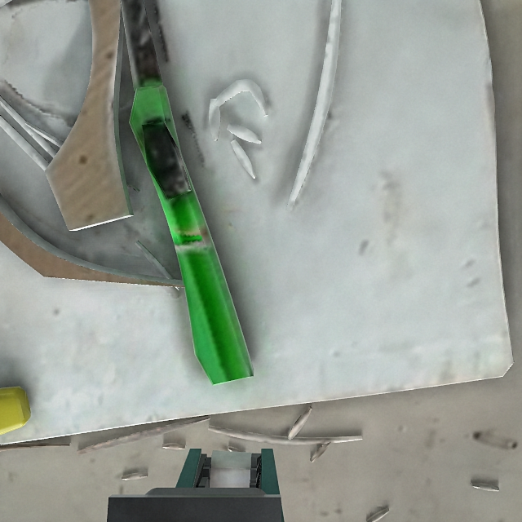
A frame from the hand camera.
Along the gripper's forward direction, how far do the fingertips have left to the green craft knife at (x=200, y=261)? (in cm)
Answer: 2.2 cm
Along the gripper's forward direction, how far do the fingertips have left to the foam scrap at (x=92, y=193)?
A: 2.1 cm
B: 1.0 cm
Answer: A: 2.1 cm
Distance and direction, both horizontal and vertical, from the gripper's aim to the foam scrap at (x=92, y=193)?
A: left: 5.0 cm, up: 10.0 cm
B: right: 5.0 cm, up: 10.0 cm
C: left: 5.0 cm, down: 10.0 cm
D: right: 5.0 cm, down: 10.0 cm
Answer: A: left: 5.0 cm, up: 10.0 cm
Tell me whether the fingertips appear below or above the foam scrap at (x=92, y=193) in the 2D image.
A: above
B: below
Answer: B: below
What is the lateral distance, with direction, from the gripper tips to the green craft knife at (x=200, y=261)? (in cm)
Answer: left: 1.2 cm
